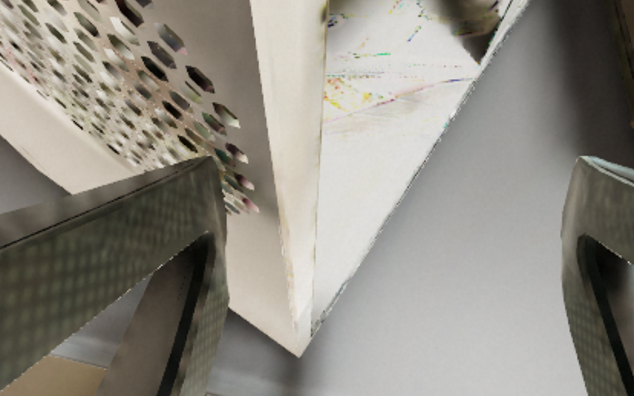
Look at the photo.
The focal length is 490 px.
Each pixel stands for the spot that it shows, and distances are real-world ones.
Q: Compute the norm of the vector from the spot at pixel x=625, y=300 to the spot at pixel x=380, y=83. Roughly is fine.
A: Somewhere around 0.26 meters.
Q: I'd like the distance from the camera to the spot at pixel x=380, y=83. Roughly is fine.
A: I'd estimate 0.31 meters.
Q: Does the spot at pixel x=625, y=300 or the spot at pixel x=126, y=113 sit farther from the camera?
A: The farther one is the spot at pixel x=126, y=113.
